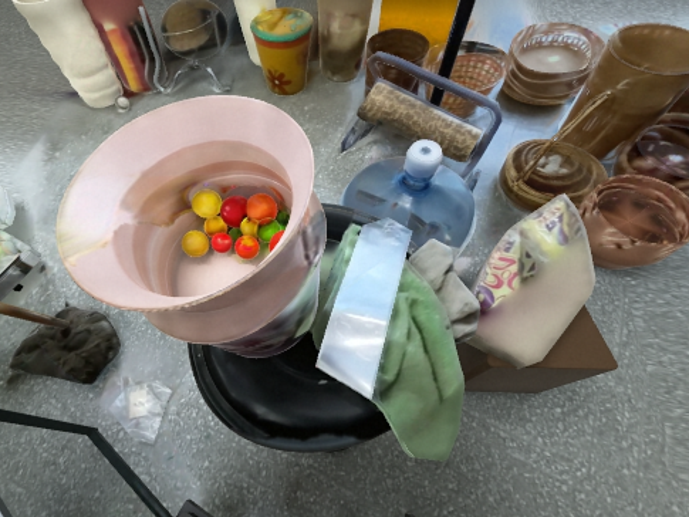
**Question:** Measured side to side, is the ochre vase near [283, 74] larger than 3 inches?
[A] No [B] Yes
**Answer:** B

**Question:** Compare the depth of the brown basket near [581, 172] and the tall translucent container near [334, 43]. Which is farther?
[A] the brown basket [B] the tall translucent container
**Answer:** B

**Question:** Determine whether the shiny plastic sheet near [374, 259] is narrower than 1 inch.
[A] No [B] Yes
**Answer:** A

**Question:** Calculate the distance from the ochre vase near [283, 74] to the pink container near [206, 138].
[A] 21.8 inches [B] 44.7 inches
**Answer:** B

